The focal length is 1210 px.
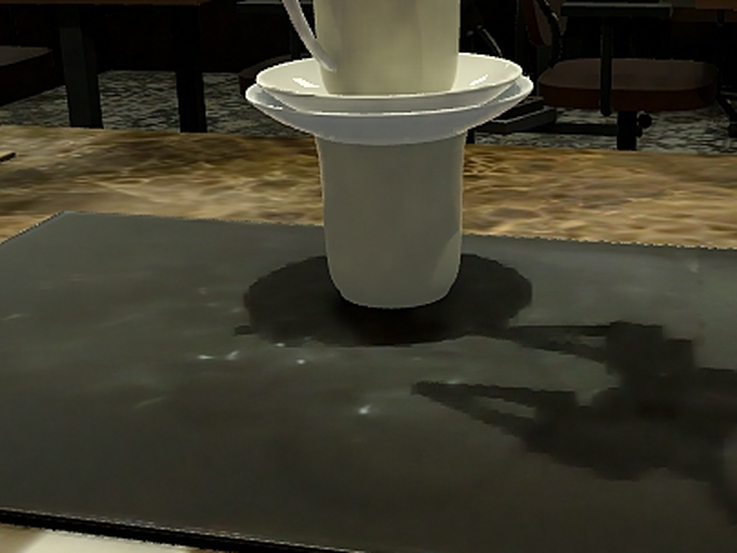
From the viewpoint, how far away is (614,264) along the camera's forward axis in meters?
0.745

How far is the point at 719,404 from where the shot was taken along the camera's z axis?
1.814ft

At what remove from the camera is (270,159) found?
3.496ft

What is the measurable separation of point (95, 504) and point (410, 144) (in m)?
0.260

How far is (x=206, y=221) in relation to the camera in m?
0.866

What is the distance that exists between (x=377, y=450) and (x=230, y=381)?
0.107 m

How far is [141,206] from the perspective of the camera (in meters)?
0.933

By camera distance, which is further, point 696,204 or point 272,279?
point 696,204

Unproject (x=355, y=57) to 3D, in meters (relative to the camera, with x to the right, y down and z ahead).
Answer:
(-0.007, -0.115, 0.636)

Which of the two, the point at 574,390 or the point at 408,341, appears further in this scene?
the point at 408,341

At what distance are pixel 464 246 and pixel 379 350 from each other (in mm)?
180

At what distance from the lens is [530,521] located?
463 mm

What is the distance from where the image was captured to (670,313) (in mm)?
663

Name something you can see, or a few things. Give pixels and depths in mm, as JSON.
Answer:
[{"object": "black mat", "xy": [131, 339], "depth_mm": 656}, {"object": "white mug", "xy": [381, 215], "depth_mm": 660}, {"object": "white saucer", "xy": [423, 130], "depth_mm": 619}]

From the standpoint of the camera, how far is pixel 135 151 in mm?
1110

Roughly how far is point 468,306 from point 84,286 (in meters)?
0.236

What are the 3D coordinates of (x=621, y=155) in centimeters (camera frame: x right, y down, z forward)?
(21.7, -10.4, 103.5)

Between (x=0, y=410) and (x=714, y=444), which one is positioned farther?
(x=0, y=410)
